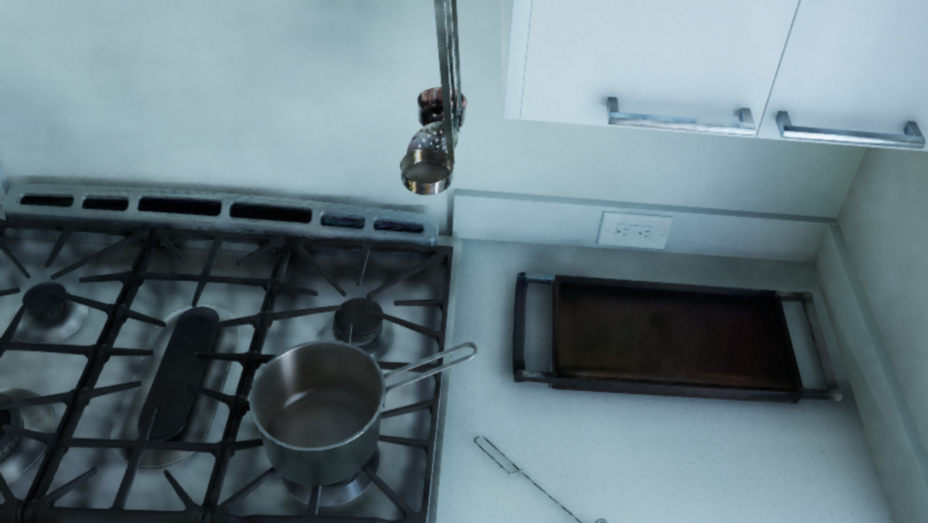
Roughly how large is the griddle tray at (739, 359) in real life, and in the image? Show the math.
Real size ≈ 52.0 cm
Opposite edges: (513, 328), (827, 351)
Size in the image = √((827 − 513)² + (351 − 328)²) = 315 px
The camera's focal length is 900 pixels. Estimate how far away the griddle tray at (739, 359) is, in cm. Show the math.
Distance from the camera = focal length × real size / size in the image = 900 × 52.0 / 315 = 148.6 cm
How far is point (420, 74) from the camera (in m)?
1.413
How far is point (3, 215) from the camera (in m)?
1.517
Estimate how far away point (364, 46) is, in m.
1.379
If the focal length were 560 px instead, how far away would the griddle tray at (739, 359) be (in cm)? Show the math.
Distance from the camera = focal length × real size / size in the image = 560 × 52.0 / 315 = 92.4 cm
